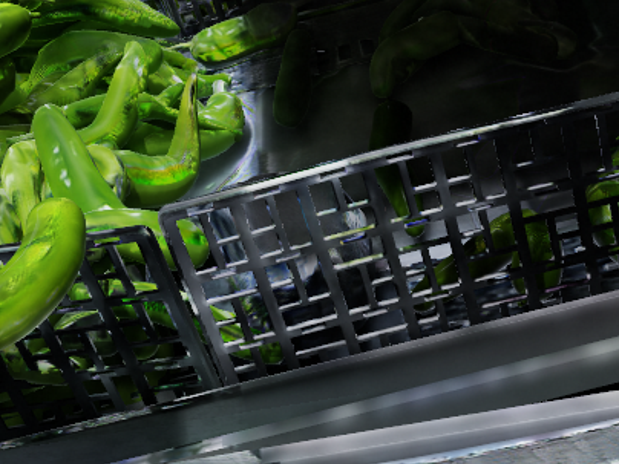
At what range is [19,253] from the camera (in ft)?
2.75

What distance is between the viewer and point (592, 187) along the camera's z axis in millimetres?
1080

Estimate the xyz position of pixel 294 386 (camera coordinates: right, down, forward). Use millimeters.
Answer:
(-10, 105, 1028)

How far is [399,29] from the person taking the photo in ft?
4.64

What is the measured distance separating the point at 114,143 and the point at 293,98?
0.19 m

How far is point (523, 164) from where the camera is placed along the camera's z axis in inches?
37.70

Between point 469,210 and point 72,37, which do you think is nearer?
point 469,210

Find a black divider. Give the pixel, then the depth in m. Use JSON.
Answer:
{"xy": [590, 281], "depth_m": 1.014}

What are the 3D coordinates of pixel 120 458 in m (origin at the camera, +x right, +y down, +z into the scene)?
(-0.130, 0.157, 1.055)

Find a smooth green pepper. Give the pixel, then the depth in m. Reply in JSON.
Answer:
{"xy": [19, 279], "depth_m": 0.821}

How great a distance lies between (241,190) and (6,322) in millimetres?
198

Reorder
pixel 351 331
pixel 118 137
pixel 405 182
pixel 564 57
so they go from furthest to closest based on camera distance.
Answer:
1. pixel 564 57
2. pixel 118 137
3. pixel 351 331
4. pixel 405 182

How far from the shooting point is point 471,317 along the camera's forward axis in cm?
102.5

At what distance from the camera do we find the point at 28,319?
0.82 m

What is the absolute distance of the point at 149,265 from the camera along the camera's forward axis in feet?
3.20

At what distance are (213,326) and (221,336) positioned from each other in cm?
1.1

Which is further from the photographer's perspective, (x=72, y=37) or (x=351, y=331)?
(x=72, y=37)

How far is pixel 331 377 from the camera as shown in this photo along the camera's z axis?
40.38 inches

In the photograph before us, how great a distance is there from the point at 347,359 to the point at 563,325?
5.86 inches
